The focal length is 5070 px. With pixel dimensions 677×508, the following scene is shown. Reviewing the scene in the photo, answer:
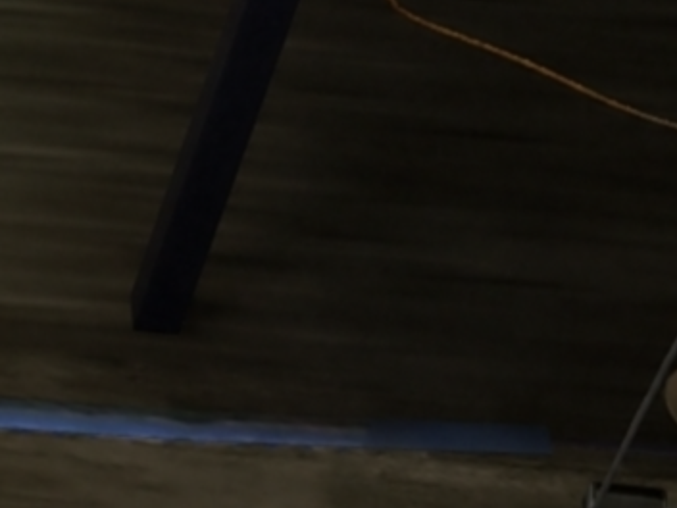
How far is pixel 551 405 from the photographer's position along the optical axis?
422.5 cm

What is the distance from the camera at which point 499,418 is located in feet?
13.79

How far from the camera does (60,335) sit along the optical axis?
13.589ft

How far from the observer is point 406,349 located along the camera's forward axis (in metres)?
4.22

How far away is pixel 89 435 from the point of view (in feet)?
13.40

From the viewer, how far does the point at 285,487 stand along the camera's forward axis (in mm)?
4100

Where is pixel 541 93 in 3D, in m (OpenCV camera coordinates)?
(0.178, -0.141, 4.450)

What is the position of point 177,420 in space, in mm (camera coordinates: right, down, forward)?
(-130, 135, 4115)

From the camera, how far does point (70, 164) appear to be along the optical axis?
426.2 cm

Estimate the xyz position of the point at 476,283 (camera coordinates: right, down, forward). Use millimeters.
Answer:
(116, 25, 4290)

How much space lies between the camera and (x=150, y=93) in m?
4.33

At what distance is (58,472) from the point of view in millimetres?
4053
